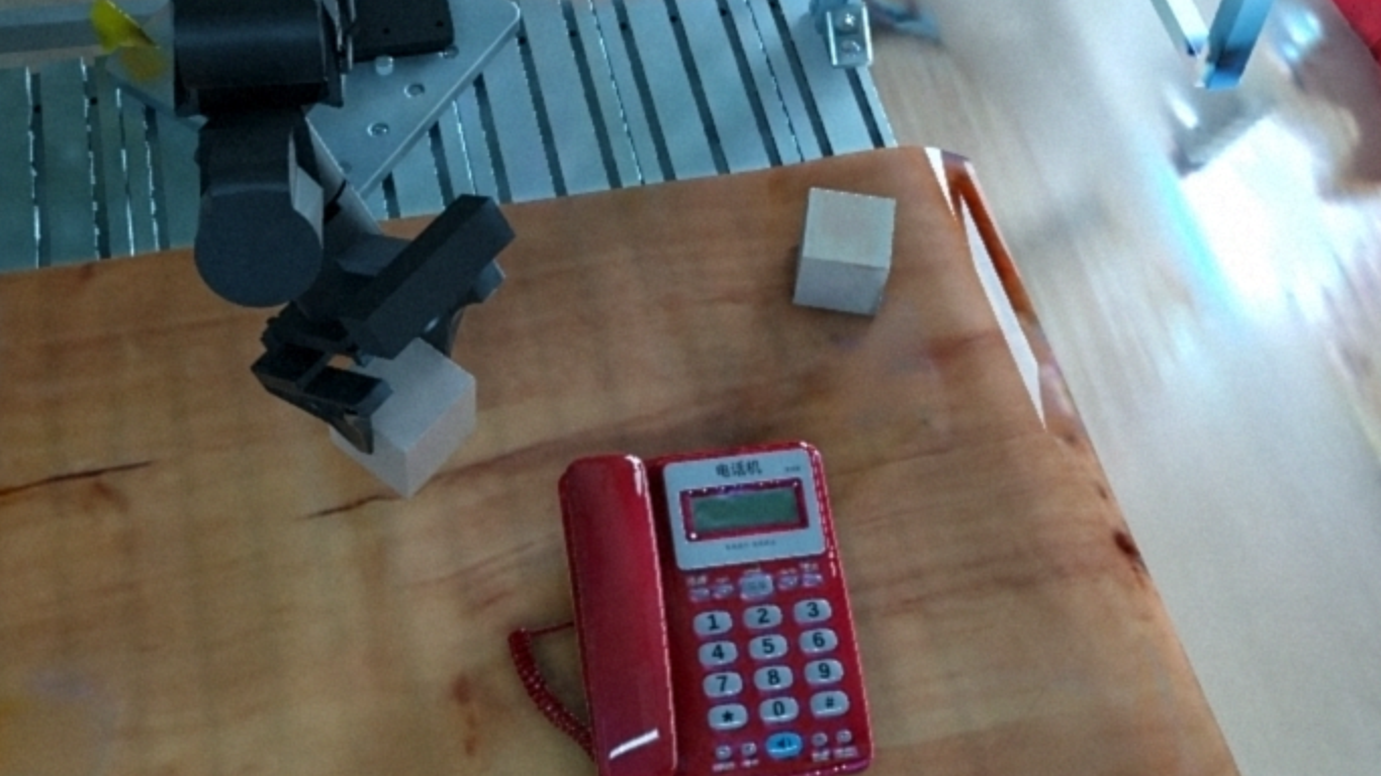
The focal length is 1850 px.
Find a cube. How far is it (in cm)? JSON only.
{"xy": [823, 271], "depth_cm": 124.7}
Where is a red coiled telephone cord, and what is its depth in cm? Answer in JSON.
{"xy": [520, 639], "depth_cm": 111.9}
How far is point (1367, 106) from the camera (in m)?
2.42
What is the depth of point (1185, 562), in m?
2.03
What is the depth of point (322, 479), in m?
1.19
